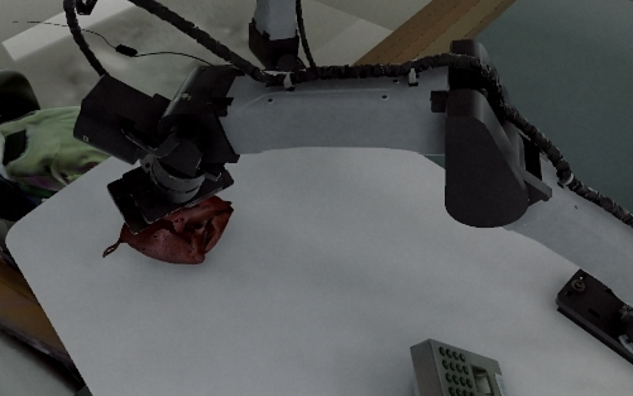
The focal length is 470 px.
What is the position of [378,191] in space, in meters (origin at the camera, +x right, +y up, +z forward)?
(0.100, 0.010, 0.757)

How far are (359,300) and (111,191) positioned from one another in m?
0.343

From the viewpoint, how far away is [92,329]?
25.36 inches

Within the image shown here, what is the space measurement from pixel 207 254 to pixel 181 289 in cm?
6.4

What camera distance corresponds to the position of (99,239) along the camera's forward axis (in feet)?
2.434

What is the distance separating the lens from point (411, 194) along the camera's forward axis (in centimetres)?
74.8

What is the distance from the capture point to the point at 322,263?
680mm

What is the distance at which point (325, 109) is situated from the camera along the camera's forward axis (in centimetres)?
36.2

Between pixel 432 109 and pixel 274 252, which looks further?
pixel 274 252

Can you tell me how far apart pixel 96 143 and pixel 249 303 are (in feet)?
1.005

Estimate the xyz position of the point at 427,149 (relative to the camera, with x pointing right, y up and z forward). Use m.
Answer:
(0.086, 0.037, 0.360)

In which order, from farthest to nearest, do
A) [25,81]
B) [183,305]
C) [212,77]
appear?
[25,81] > [183,305] > [212,77]

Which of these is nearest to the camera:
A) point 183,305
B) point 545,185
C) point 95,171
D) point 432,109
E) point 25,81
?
point 432,109

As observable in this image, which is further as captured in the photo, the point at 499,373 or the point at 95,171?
the point at 95,171

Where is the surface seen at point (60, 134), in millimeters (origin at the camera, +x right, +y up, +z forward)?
(-879, 216, 1618)

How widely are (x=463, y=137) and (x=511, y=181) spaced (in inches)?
2.24

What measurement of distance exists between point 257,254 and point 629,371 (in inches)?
19.64

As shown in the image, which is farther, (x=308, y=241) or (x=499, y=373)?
(x=308, y=241)

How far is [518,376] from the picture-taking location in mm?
558

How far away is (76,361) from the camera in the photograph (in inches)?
24.29

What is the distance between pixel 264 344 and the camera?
61.0 cm

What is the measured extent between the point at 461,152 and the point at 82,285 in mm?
594

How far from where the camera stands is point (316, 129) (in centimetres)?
37.9
